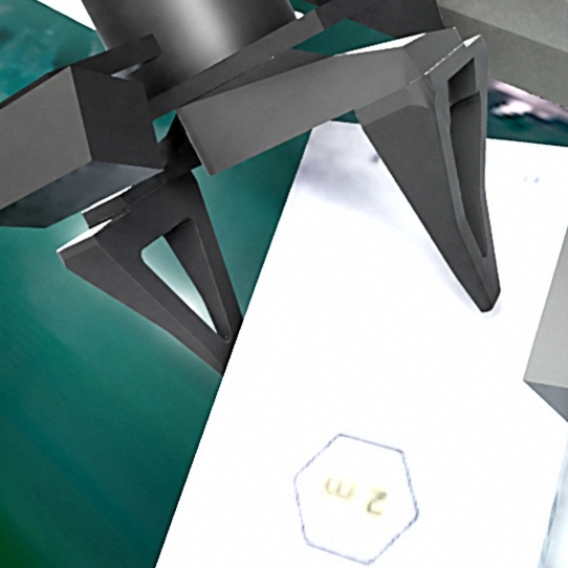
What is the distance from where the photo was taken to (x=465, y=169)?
0.288 meters

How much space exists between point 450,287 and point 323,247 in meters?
0.046

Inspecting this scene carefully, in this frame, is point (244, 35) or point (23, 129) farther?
point (244, 35)

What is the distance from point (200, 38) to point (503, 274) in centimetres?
12.1

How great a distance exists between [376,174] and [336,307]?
51 millimetres

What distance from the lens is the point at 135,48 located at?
0.785 feet

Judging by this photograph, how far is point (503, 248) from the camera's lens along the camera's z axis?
306 millimetres

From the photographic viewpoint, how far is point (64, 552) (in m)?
0.443

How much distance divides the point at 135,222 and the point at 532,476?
147 mm

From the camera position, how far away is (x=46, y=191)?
207 mm

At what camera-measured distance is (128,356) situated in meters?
0.477

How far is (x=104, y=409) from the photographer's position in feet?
1.538

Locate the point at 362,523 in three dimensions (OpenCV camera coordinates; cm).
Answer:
(2.3, 7.2, 28.4)

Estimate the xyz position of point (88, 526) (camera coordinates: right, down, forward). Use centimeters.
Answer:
(-9.4, 11.7, 44.5)

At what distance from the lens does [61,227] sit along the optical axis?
529 millimetres

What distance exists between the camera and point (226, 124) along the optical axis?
0.860 ft

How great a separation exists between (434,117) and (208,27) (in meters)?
0.070

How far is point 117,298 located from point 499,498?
0.441 ft

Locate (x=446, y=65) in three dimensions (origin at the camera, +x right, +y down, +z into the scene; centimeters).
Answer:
(4.3, -5.8, 25.2)
